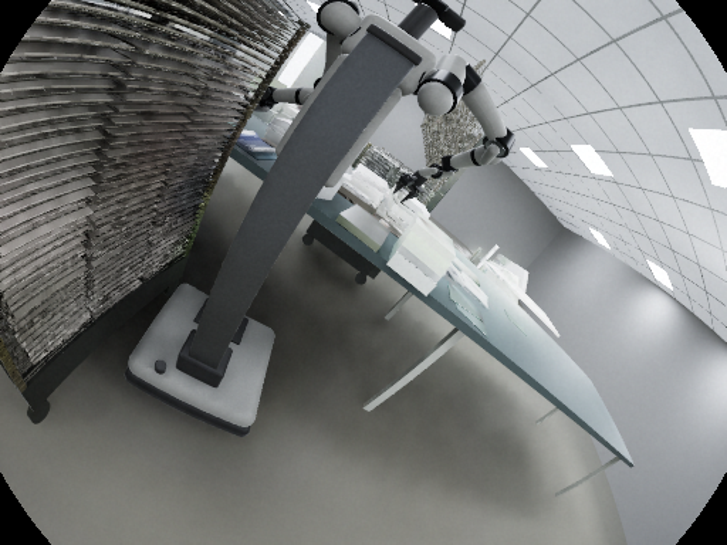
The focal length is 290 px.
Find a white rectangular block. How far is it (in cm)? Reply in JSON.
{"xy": [409, 271], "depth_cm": 90.9}
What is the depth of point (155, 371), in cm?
68.0
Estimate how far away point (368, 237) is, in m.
0.93
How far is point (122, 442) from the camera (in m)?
0.57
